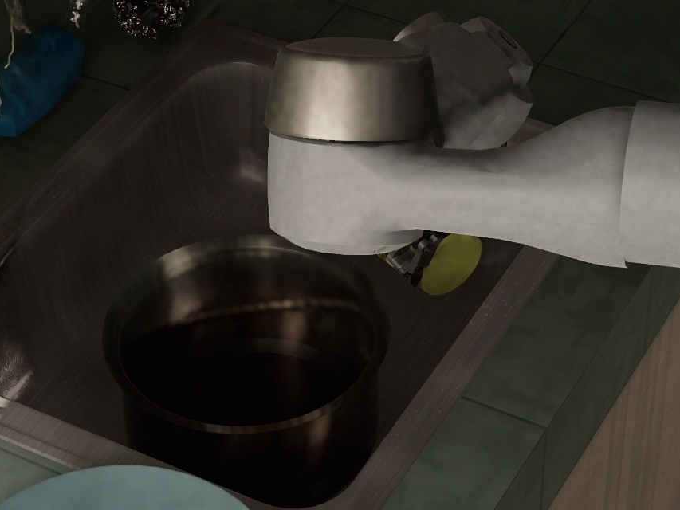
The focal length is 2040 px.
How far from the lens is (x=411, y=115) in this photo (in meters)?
1.12

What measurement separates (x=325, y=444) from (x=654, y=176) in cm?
58.5

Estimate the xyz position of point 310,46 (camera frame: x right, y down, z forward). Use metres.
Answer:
(-0.016, -0.115, 1.124)

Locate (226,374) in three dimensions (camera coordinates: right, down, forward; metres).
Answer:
(-0.098, 0.103, 1.751)

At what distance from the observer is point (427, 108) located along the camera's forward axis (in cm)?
113.8

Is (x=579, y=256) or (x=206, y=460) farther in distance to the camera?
(x=206, y=460)

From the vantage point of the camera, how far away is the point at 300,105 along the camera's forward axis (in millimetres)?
1108

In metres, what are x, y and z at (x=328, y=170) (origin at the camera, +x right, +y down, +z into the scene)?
(-0.006, -0.046, 1.104)

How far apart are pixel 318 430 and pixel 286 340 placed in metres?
0.20

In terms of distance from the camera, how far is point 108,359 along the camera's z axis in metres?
1.60

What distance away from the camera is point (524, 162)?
1.09m

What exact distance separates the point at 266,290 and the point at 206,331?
66 mm

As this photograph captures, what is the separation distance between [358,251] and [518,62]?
380mm

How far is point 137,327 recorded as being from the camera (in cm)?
167.8

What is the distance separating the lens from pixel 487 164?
1093 millimetres

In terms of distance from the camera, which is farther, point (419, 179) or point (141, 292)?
point (141, 292)

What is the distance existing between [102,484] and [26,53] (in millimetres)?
524

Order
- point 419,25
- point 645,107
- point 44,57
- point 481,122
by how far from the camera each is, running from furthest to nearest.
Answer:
point 44,57 → point 419,25 → point 481,122 → point 645,107

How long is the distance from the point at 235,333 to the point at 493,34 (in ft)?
1.40

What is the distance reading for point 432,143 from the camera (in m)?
1.14

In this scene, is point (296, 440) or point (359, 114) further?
point (296, 440)

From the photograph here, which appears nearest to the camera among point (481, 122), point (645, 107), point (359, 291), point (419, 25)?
point (645, 107)

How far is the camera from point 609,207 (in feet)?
3.52
